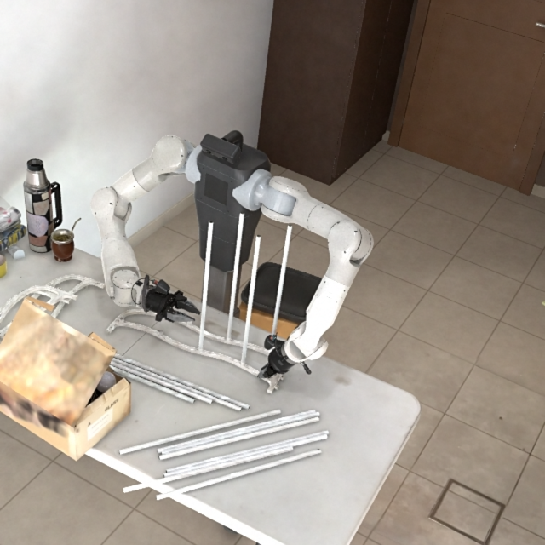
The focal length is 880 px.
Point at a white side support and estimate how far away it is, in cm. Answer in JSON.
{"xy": [121, 323], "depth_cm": 285.2}
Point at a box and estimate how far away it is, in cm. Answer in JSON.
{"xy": [63, 367], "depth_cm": 236.4}
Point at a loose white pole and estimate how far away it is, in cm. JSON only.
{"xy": [243, 456], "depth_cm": 246.5}
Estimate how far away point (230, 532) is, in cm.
307.7
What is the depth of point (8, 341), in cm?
244.3
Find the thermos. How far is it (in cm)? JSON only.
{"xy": [42, 241], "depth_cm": 308.4}
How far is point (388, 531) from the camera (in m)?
3.191
